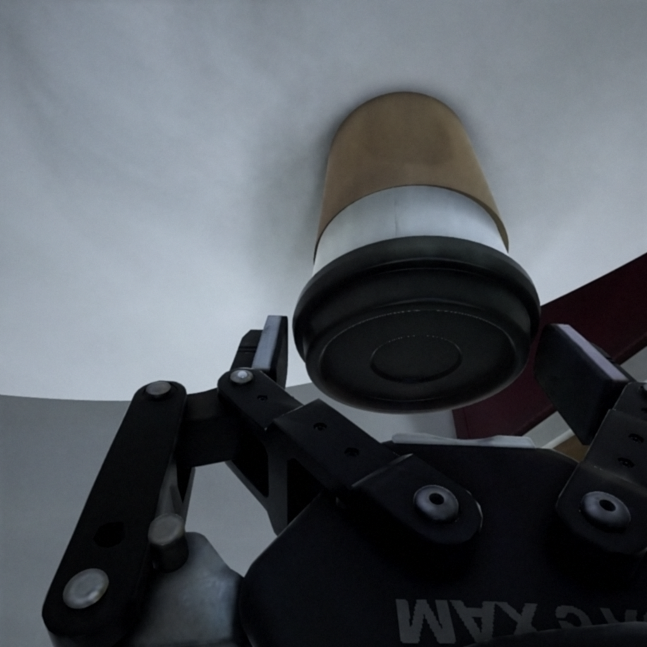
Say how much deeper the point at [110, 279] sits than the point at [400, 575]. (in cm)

approximately 20.5 cm

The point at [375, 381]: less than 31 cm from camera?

yes

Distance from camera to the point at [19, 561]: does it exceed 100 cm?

no

